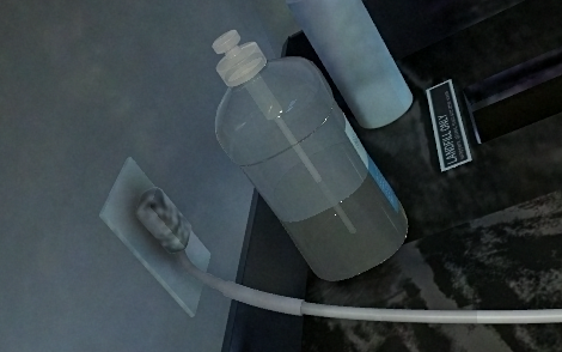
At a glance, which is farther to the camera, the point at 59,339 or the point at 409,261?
the point at 409,261

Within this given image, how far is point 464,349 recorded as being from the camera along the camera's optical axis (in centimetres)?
52.2

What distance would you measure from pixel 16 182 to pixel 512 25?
0.688 meters

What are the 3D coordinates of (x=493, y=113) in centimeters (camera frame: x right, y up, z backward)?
(27.2, 8.1, -84.7)

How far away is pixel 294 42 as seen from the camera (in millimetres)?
957

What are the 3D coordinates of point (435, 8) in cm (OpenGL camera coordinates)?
(21.5, 23.2, -91.1)

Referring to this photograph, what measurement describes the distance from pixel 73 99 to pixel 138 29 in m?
0.153

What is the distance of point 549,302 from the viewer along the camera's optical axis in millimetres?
514

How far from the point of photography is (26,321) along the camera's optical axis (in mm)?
363

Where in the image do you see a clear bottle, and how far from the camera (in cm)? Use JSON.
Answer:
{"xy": [266, 111], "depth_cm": 56.0}

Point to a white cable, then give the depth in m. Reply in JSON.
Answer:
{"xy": [172, 229], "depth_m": 0.487}

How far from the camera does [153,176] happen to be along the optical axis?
0.534 metres

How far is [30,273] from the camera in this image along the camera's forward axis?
1.240ft

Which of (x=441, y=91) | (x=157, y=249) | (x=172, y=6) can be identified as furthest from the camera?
(x=441, y=91)

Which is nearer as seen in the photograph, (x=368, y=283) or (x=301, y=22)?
(x=368, y=283)

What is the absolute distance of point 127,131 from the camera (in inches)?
20.66

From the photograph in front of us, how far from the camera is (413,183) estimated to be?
71.8 cm

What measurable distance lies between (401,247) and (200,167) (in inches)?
8.41

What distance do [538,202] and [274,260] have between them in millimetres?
248
